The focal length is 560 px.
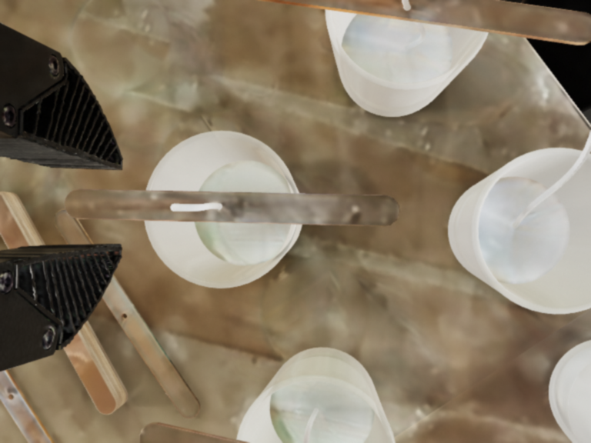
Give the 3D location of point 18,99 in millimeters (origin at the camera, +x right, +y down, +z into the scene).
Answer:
(-65, -28, 131)

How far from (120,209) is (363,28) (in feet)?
0.43

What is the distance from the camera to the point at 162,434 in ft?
0.65

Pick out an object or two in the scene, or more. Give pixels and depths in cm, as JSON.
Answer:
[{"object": "brown wooden wick holder", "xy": [186, 410], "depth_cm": 26.9}]

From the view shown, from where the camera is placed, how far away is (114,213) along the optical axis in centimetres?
20.0

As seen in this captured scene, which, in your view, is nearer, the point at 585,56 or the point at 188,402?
the point at 188,402

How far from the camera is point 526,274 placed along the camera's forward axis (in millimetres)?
234

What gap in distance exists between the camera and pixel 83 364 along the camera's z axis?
0.26 metres

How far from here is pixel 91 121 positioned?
0.558 feet

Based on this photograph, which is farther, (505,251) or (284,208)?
(505,251)

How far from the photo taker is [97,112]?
17.2 centimetres

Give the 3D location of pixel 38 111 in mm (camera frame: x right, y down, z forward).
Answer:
(-63, -27, 138)

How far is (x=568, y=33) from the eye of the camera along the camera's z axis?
185 mm

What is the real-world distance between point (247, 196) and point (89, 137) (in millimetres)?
55

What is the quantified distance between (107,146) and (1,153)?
32mm

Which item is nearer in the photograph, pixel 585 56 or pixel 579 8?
pixel 579 8

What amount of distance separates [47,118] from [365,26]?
150 millimetres

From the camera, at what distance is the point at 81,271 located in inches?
6.45
